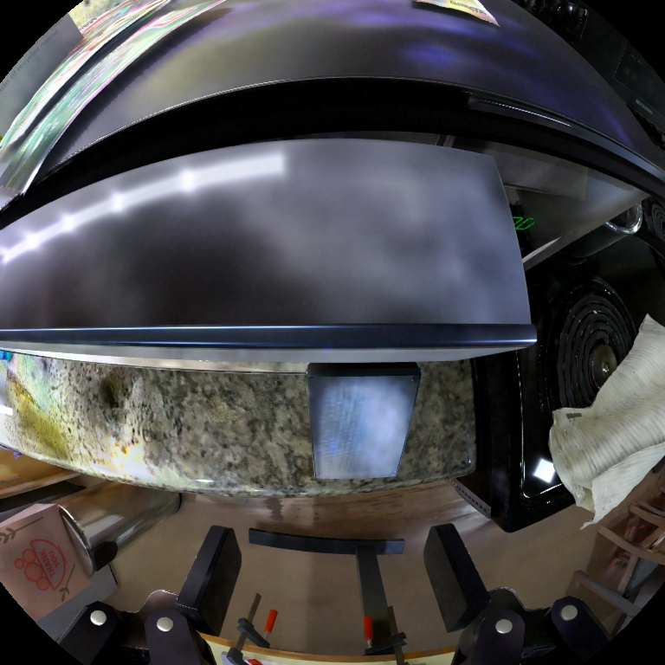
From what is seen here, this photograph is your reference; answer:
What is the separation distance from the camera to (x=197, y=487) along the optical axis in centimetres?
29.8

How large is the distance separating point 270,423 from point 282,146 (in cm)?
30.9

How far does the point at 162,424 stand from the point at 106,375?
4.75 inches

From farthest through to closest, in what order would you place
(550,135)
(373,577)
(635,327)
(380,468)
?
(373,577) > (635,327) > (380,468) > (550,135)

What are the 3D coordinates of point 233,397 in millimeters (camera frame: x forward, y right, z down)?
(313, -115, 75)

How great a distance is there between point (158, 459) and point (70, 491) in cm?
158.6

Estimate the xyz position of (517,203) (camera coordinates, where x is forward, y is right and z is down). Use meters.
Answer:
(0.079, 0.065, -0.045)

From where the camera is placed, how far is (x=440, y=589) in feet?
0.198

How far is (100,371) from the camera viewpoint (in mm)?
320

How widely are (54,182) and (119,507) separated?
3.812 feet

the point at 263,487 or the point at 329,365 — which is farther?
the point at 263,487

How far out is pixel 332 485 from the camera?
11.71 inches

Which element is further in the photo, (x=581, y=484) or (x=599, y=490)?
(x=581, y=484)

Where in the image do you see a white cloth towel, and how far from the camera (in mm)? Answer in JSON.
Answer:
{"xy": [620, 421], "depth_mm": 198}

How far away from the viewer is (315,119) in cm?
4.0

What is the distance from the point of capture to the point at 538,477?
0.788ft

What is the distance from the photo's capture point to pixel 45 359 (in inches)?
12.74

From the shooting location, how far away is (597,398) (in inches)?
8.96

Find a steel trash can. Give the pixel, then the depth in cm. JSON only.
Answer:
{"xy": [126, 520], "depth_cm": 68.2}
